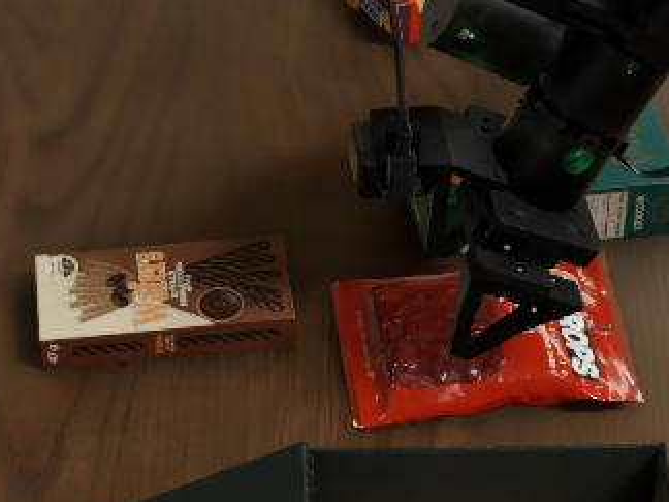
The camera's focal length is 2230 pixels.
Question: what's the real distance the point at 589,255 to the point at 221,127
In centimeters, please. Roughly is fine. Leave out the unit.
Answer: 35

Question: What's the camera depth reading for the point at 120,195, in centimeters? Roughly is fine. Leave out the unit.
Answer: 141

Question: From the camera's point of view, which is nearer: the point at 221,127 or the point at 589,255?
Answer: point at 589,255

Question: Can you tell how far the point at 188,486 is from the camera, in centimeters? Roughly is fine. Leave out the unit.
Answer: 115

Question: Estimate the camera's range to the point at 521,58. In centimeters, please. Roughly is fine. Leave out the unit.
Answer: 114

Question: Next, the distance between the point at 521,58 and the point at 188,486. In centimeters, please. Roughly is fine. Leave out the unit.
Answer: 28

Question: From the camera, how far is the point at 176,387, in centimeters? Roughly is fine. Leave out the unit.
Answer: 128

